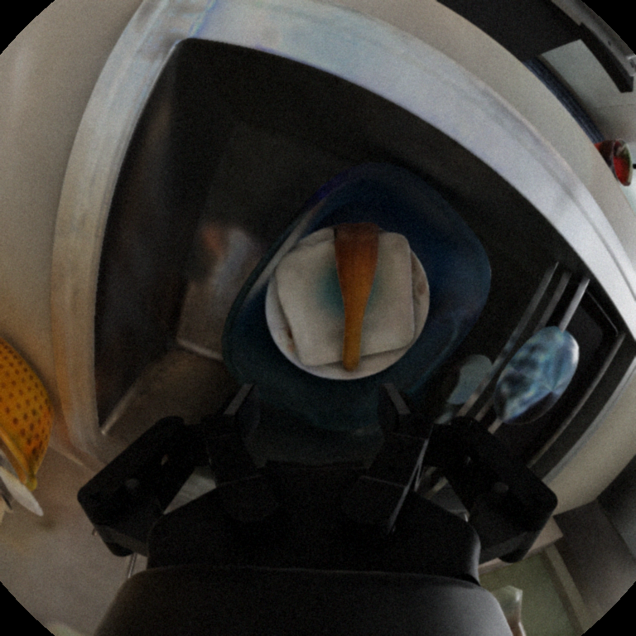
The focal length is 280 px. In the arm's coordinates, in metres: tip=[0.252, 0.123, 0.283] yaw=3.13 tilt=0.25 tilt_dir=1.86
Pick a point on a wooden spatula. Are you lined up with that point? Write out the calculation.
Wooden spatula: pixel (363, 262)
Going straight down, the gripper lands at: (307, 283)
Offset right in the image ~ 0.062 m
Offset up in the image ~ 0.033 m
Image right, in the arm's axes = (cos(yaw), sin(yaw)) = (cos(3.13), sin(3.13)) = (-1.000, 0.012)
Image up, in the arm's axes = (-sin(yaw), cos(yaw)) = (-0.012, -1.000)
Move = offset right * image right + offset up * image up = 0.062 * (-1.000, 0.012) + 0.033 * (-0.012, -1.000) = (-0.062, -0.032) m
New position = tip + move = (0.252, 0.123) + (-0.062, -0.032) = (0.190, 0.091) m
Distance to move = sqrt((-0.062)**2 + (-0.032)**2) = 0.070 m
Lined up (within 0.02 m)? 0.070 >= 0.02, so no
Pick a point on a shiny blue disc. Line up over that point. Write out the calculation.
Shiny blue disc: pixel (537, 390)
Going straight down, the gripper lands at: (307, 283)
Offset right in the image ~ 0.238 m
Offset up in the image ~ -0.068 m
Image right, in the arm's axes = (cos(yaw), sin(yaw)) = (cos(3.13), sin(3.13)) = (-1.000, 0.012)
Image up, in the arm's axes = (-sin(yaw), cos(yaw)) = (-0.012, -1.000)
Move = offset right * image right + offset up * image up = 0.238 * (-1.000, 0.012) + (-0.068) * (-0.012, -1.000) = (-0.237, 0.071) m
New position = tip + move = (0.252, 0.123) + (-0.237, 0.071) = (0.015, 0.194) m
Distance to move = sqrt((-0.237)**2 + 0.071**2) = 0.247 m
Lined up before moving (within 0.02 m)? 0.247 >= 0.02, so no
